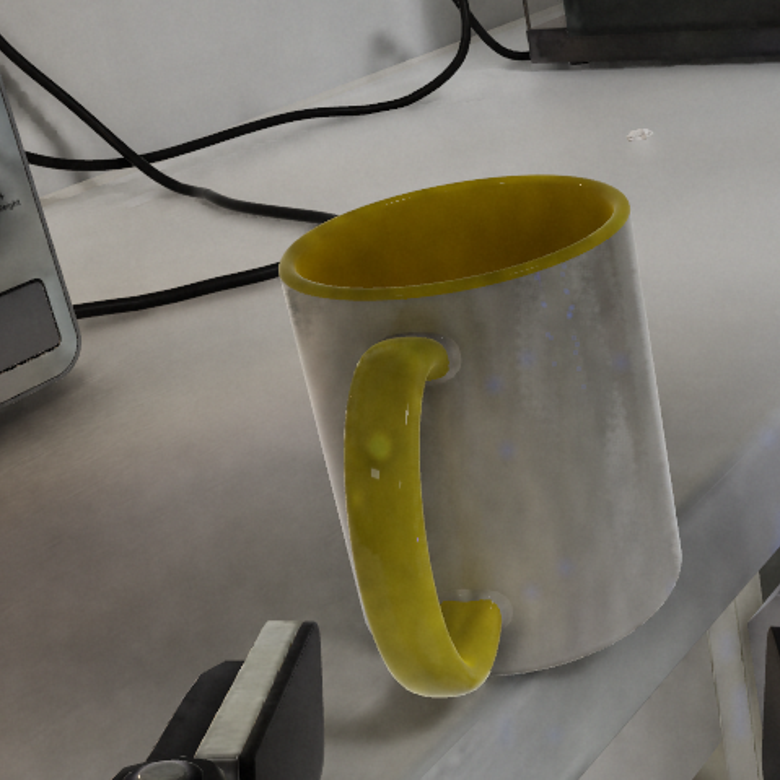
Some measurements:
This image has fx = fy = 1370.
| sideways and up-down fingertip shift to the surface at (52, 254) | 19.1 cm to the left; 0.8 cm up |
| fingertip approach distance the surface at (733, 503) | 20.5 cm |
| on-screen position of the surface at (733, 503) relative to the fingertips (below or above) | above |
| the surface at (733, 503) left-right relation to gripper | right |
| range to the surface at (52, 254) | 50.6 cm |
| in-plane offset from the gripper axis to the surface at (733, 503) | 4.8 cm to the right; 4.5 cm down |
